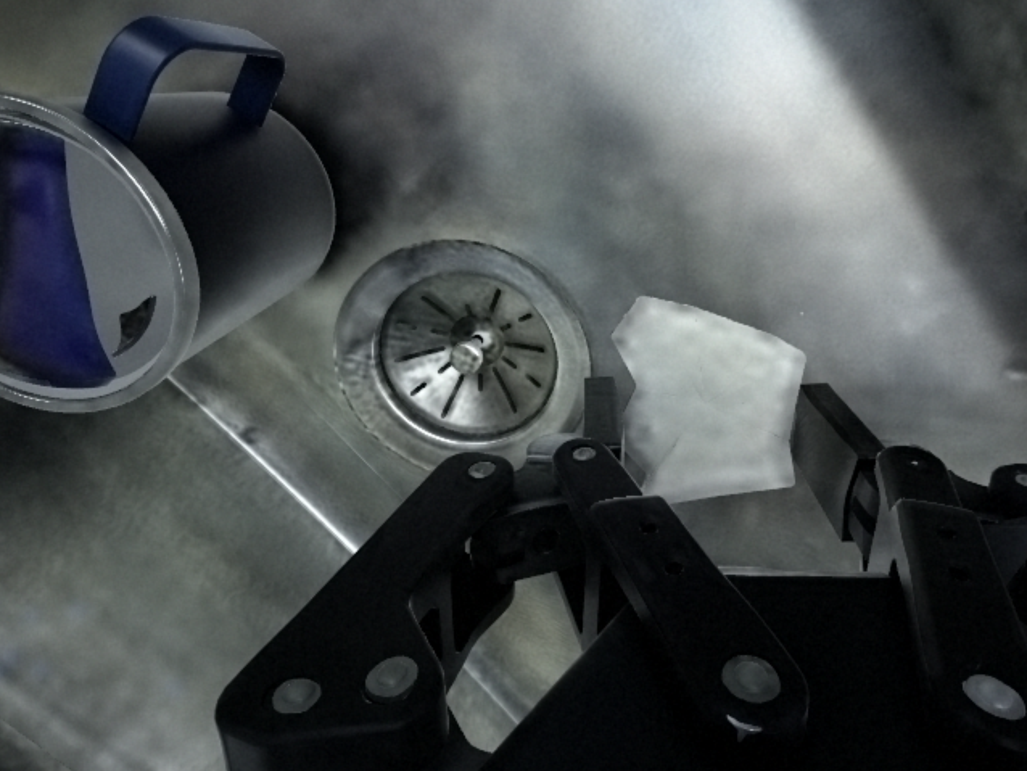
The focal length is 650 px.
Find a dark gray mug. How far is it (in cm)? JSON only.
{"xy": [247, 168], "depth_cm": 21.8}
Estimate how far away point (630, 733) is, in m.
0.069
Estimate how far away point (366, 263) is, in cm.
28.5
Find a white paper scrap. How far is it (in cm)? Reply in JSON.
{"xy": [704, 374], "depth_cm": 16.3}
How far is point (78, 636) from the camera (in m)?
0.231
